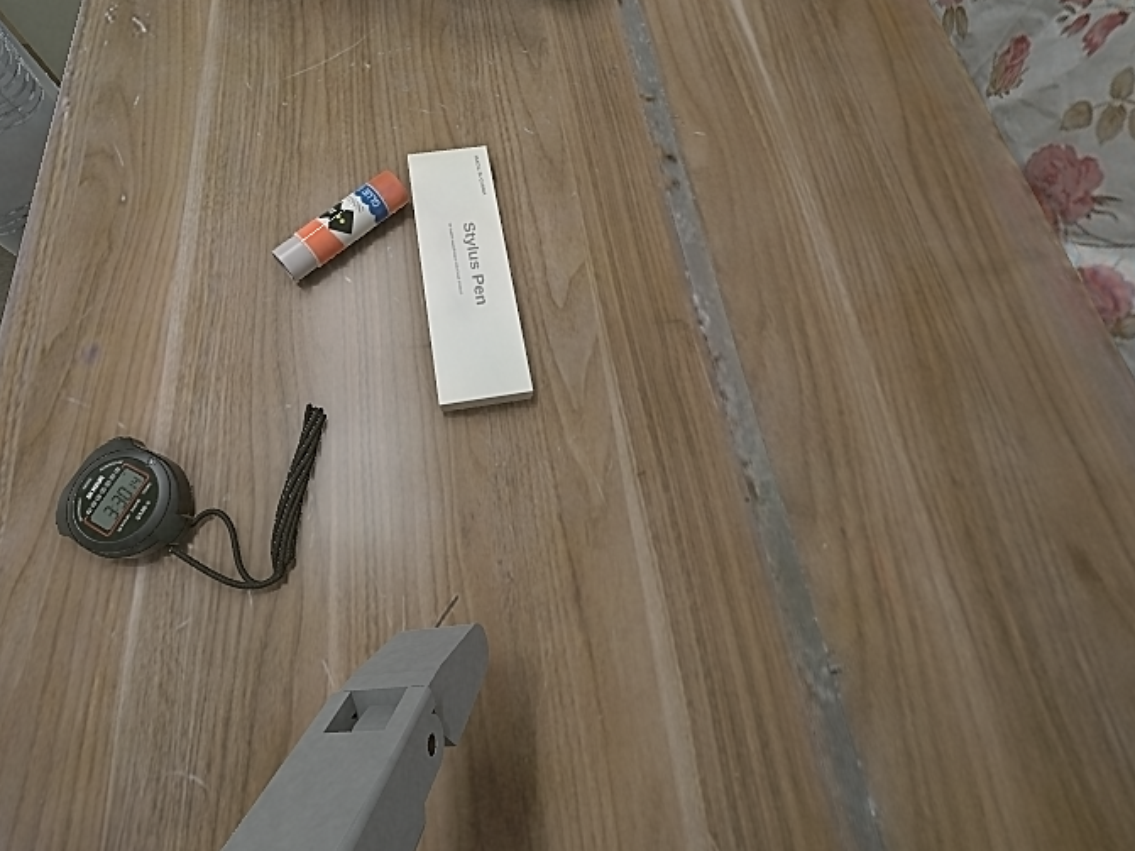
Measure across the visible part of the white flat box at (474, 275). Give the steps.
Physical size ≈ 5.8 cm
Edge pixels: (422, 283), (510, 271)
Size in pixels = √((510 - 422)² + (283 - 271)²) = 89 px
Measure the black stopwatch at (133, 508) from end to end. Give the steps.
Physical size ≈ 7.1 cm
Edge pixels: (76, 472), (182, 539)
Size in pixels = √((182 - 76)² + (539 - 472)²) = 125 px
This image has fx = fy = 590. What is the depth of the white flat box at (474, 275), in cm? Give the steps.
Depth = focal length · physical size / size in pixels = 590 · 5.8 / 89 = 38.4 cm
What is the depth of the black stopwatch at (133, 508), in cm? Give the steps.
Depth = focal length · physical size / size in pixels = 590 · 7.1 / 125 = 33.5 cm
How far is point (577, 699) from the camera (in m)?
0.31
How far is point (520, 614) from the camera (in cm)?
32.6
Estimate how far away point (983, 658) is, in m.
0.32
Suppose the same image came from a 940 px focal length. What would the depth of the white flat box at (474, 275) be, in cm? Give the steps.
Depth = focal length · physical size / size in pixels = 940 · 5.8 / 89 = 61.3 cm
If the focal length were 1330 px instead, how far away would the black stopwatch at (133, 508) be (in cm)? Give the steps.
Depth = focal length · physical size / size in pixels = 1330 · 7.1 / 125 = 75.5 cm
